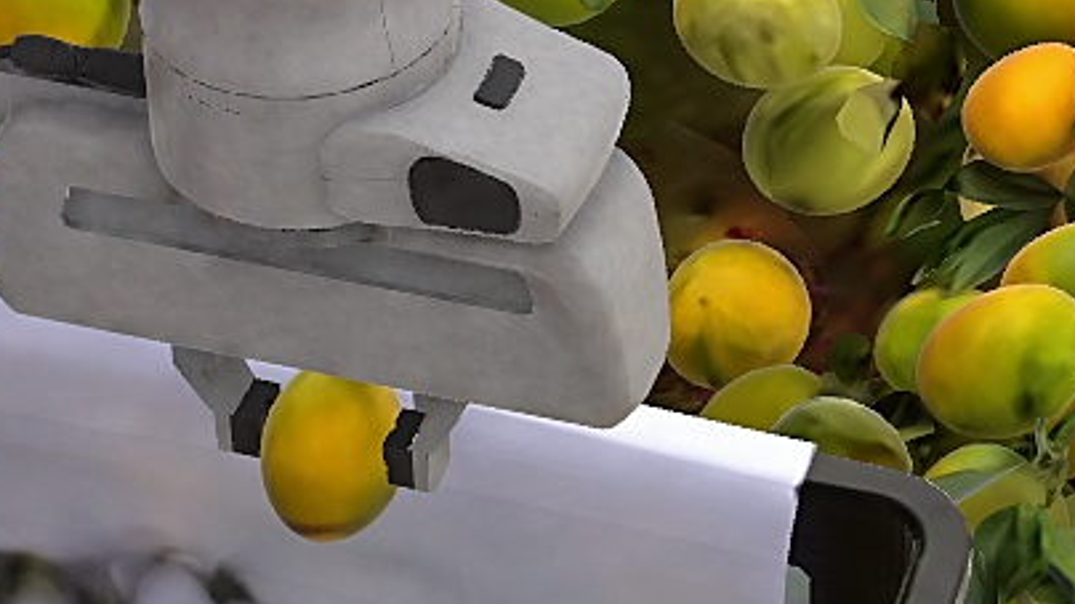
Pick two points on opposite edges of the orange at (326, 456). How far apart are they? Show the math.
True span ≈ 3.6 cm
Opposite edges: (260, 454), (382, 458)
Span in the image = √((382 - 260)² + (458 - 454)²) = 122 px
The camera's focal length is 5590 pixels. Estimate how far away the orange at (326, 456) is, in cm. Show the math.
Distance from the camera = focal length · true span / span in the image = 5590 · 3.6 / 122 = 165.0 cm
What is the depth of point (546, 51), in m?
1.548
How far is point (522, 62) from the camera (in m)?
1.543
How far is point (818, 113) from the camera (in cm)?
209.9
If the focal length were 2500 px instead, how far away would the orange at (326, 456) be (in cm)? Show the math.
Distance from the camera = focal length · true span / span in the image = 2500 · 3.6 / 122 = 73.8 cm
